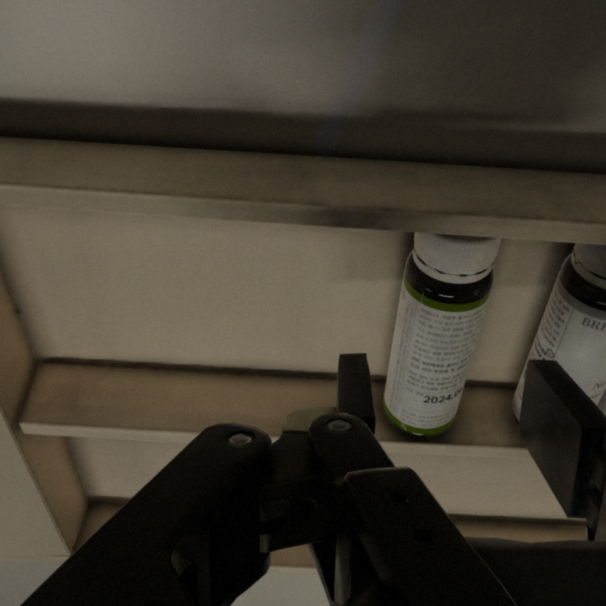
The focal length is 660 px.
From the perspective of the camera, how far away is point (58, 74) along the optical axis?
159 mm

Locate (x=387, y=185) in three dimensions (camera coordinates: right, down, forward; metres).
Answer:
(0.020, -0.028, 0.158)

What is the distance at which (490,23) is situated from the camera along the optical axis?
0.482 ft

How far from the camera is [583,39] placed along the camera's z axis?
0.15 metres

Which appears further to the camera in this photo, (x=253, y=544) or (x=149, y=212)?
(x=149, y=212)

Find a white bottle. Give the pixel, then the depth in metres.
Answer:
[425,357], 0.183 metres

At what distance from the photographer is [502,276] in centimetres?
19.4

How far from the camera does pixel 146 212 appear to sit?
15.3cm

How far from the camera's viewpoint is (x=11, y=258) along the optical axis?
197 millimetres

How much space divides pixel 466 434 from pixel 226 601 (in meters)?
0.12

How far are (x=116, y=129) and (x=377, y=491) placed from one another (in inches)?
4.63

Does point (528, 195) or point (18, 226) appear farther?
point (18, 226)

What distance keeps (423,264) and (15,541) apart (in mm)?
201

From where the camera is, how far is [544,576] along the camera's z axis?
8.9cm

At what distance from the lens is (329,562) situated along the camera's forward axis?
122 mm

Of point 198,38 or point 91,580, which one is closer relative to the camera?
point 91,580

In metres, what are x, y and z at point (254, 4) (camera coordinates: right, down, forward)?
(-0.011, -0.066, 0.146)

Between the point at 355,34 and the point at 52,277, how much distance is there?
11.5 centimetres
